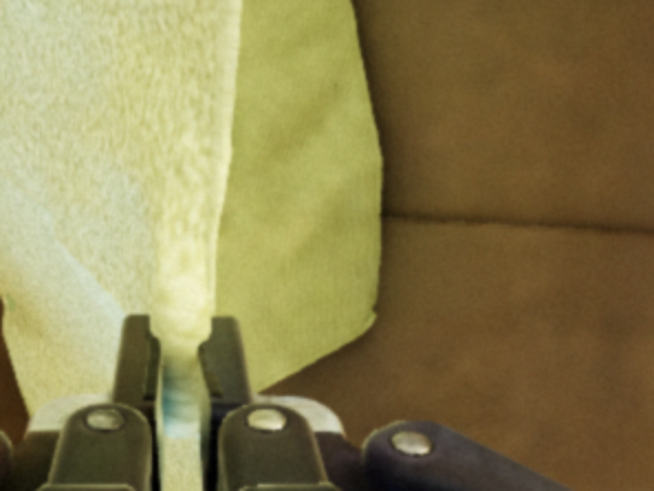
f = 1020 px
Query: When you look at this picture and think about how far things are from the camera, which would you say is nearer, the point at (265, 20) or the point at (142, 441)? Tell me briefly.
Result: The point at (142, 441), it seems.
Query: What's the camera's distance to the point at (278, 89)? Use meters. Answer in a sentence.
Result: Its depth is about 0.409 m.
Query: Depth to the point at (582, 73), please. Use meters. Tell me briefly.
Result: Around 0.434 m.
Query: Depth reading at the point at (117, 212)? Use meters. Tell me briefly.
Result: Approximately 0.210 m.
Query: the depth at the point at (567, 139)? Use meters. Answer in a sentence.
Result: That's 0.443 m.
